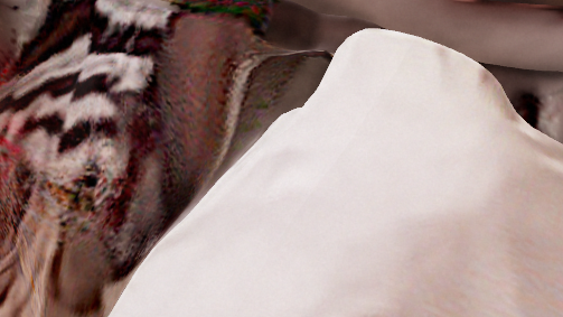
Question: Give me the depth of pixel [226, 178].
Answer: The camera is 0.386 meters from pixel [226, 178].

Question: How much depth separates pixel [357, 114] from pixel [103, 89]?
Answer: It's 0.099 meters farther away.

Question: Am I right that pixel [273, 173] is closer to the camera than pixel [232, 118], or not?
Answer: Yep.

Question: What's the distance between pixel [273, 173] and pixel [61, 225]?
Answer: roughly 0.190 meters

Question: For this image, is pixel [114, 280] less than 1 meter away from the camera?
Answer: Yep.

Question: Pixel [61, 225] is how far from the camera?
Answer: 0.480 meters or so.

Question: Please give distance of pixel [357, 114] from pixel [226, 178].
Answer: Estimated: 0.076 meters.

Question: Please determine how far apart pixel [232, 118] and pixel [114, 280] are.
Answer: ~0.126 meters

